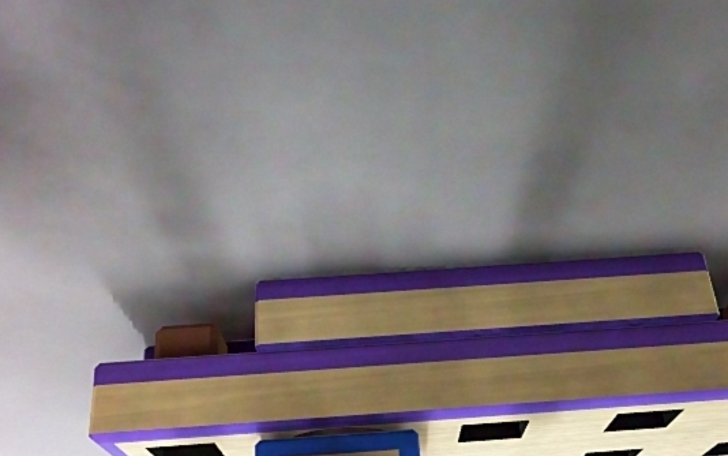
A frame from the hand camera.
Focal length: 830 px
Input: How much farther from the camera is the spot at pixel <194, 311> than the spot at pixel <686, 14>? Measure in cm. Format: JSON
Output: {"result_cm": 7.6}
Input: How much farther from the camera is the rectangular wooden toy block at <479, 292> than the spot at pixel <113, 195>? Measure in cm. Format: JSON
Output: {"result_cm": 2.6}
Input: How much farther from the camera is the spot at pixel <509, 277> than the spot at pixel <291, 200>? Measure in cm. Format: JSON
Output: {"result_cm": 2.3}
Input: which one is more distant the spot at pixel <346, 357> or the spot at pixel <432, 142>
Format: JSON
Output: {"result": "spot at pixel <346, 357>"}
